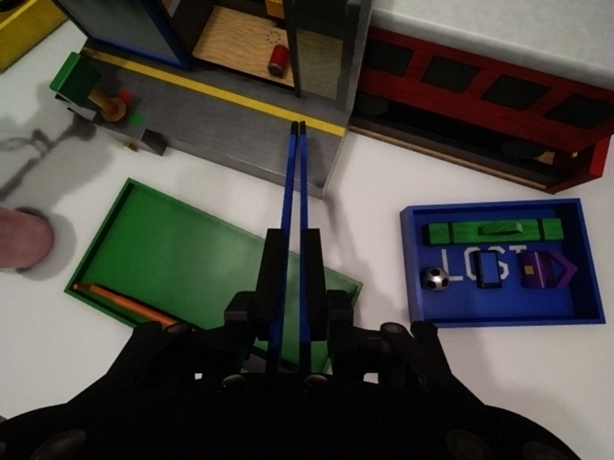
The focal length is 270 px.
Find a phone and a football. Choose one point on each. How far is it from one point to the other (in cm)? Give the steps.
Phone: at (484, 276), depth ≈ 23.9 cm
Football: at (434, 279), depth ≈ 22.8 cm
Gap in the image plane ≈ 4.9 cm
Depth gap = 23.9 - 22.8 = 1.1 cm
Total distance = √(gap in the image plane² + depth gap²) = √(4.9² + 1.1²) = 5.0 cm
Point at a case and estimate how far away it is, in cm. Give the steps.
Position in the image: (533, 228)
Edge pixels: (422, 234), (561, 229)
Size in the image = √((561 - 422)² + (234 - 229)²) = 139 px
Real size ≈ 11.6 cm
Depth = focal length × real size / size in the image = 270 × 11.6 / 139 = 22.5 cm
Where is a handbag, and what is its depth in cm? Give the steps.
Position in the image: (535, 263)
Edge pixels: (546, 250), (548, 288)
Size in the image = √((548 - 546)² + (288 - 250)²) = 38 px
Real size ≈ 3.2 cm
Depth = focal length × real size / size in the image = 270 × 3.2 / 38 = 22.7 cm
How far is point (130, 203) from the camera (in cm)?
27.6
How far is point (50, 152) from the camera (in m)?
0.295
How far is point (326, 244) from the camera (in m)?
0.263
